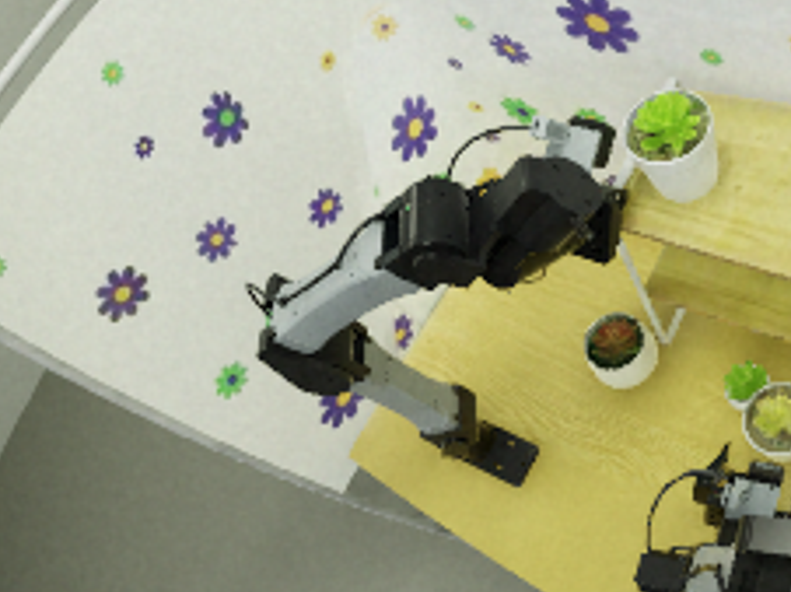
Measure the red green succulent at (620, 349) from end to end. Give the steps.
Physical span ≈ 11.1 cm
Edges: (593, 322), (647, 376)
Span in the image = √((647 − 593)² + (376 − 322)²) = 76 px
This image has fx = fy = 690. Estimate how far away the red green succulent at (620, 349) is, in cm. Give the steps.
Depth = focal length × physical span ÷ span in the image = 690 × 11.1 ÷ 76 = 100.8 cm
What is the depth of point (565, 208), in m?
0.519
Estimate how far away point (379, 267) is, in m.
0.565
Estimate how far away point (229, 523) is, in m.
2.047
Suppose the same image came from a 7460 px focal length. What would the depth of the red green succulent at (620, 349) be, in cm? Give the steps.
Depth = focal length × physical span ÷ span in the image = 7460 × 11.1 ÷ 76 = 1089.6 cm
